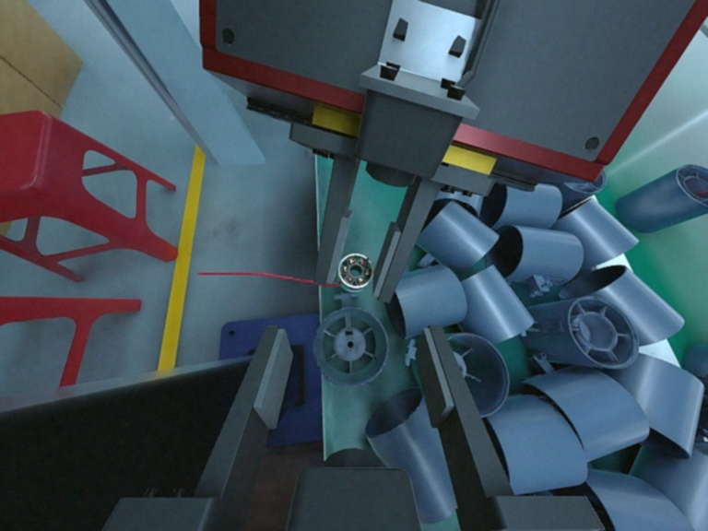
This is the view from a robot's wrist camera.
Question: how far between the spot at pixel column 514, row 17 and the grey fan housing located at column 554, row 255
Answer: 18.4 cm

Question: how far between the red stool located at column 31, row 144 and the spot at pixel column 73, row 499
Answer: 95.5 cm

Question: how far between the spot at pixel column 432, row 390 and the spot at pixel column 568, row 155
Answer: 10.6 cm

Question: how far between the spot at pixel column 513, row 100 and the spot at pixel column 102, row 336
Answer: 129.1 cm

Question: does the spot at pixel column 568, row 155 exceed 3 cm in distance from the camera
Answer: Yes

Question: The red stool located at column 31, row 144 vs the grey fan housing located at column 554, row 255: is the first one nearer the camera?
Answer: No

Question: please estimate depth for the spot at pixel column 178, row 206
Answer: 101.0 cm

